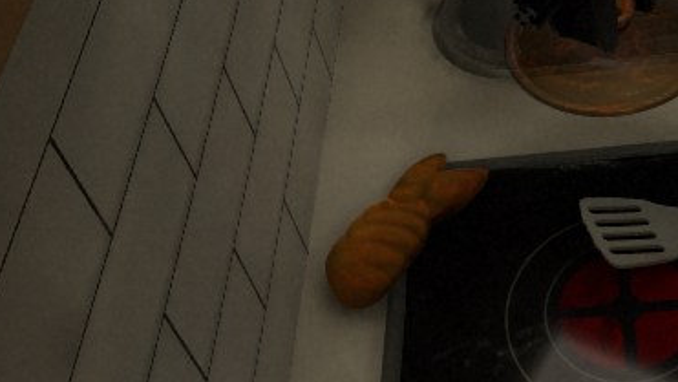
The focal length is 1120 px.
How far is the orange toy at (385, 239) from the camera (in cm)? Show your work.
True size ≈ 7.0 cm
Endpoints: (334, 296), (449, 170)
Size in pixels = √((449 - 334)² + (296 - 170)²) = 171 px
Depth = focal length · true size / size in pixels = 1120 · 7.0 / 171 = 45.8 cm
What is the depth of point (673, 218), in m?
0.440
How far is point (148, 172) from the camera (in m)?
0.315
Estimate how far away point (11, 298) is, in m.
0.239
